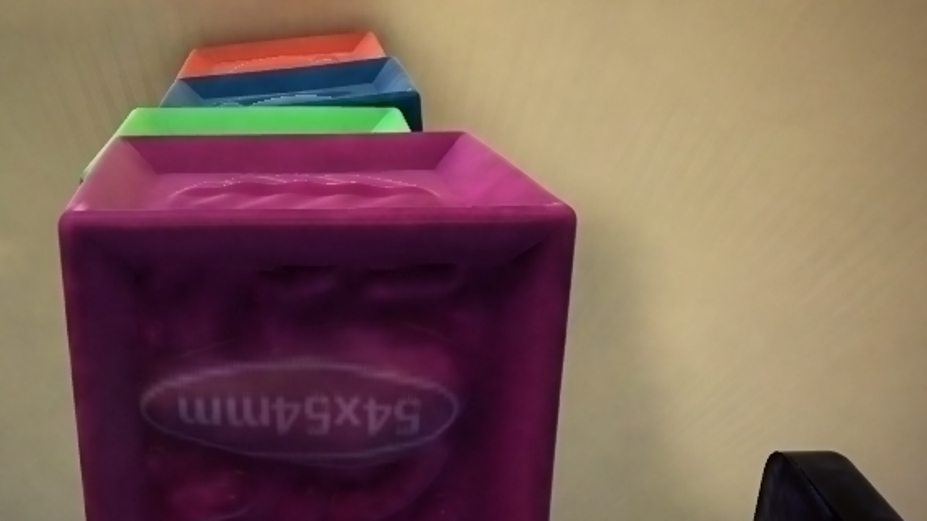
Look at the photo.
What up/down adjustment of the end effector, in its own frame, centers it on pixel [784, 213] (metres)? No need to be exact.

0.04 m down.

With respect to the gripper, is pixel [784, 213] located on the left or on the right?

Right.

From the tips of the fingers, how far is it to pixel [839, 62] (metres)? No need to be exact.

0.27 m.

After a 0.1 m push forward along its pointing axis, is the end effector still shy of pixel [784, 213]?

Yep.

